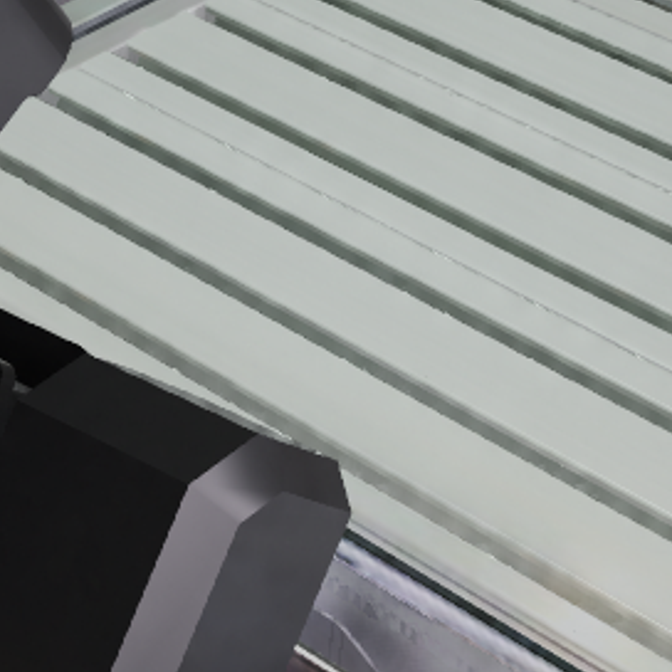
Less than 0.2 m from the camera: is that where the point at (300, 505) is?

no

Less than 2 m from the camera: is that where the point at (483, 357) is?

yes

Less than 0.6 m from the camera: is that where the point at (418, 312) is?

no

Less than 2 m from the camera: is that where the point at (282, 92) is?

yes

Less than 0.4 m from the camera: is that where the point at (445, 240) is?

no

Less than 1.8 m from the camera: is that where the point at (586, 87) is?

yes

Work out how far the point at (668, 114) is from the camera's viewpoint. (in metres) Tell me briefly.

Around 0.976 m.

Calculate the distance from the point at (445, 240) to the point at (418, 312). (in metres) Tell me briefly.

That's roughly 0.042 m.

